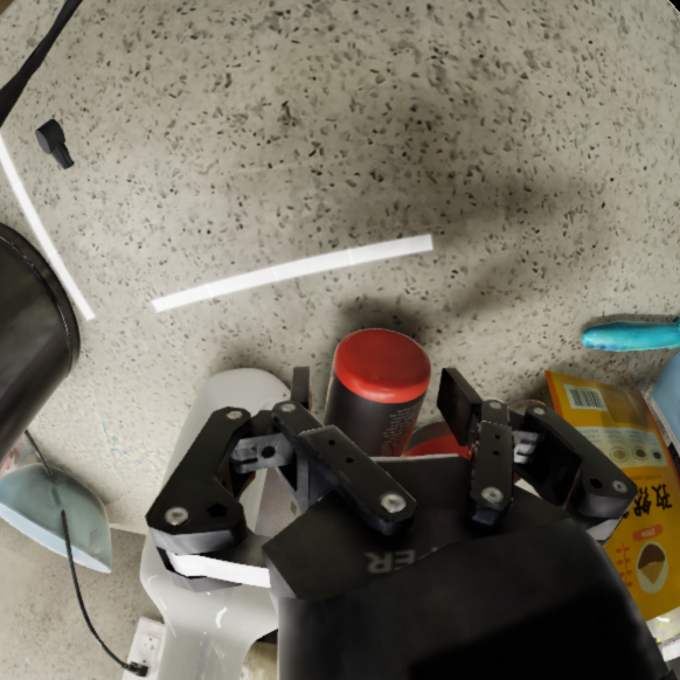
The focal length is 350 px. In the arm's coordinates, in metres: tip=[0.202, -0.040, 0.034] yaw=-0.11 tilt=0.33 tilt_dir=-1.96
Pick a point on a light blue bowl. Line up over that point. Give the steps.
Light blue bowl: pixel (43, 501)
Where the gripper would land: (372, 344)
Gap right in the picture ≈ -0.354 m
Gap up in the picture ≈ -0.228 m
Picture right, in the arm's axes = (cos(yaw), sin(yaw)) = (cos(-0.11), sin(-0.11)) = (0.994, -0.110)
Picture up, in the arm's axes = (-sin(yaw), cos(yaw)) = (0.110, 0.994)
Move = gap right × picture right + gap up × picture up = -0.354 × (0.994, -0.110) + (-0.228) × (0.110, 0.994) = (-0.377, -0.188) m
Target = tip + move = (0.202, -0.040) + (-0.377, -0.188) = (-0.175, -0.228) m
Distance to move = √((-0.377)² + (-0.188)²) = 0.421 m
Lined up before the move (within 0.02 m)? 0.421 ≥ 0.02, so no
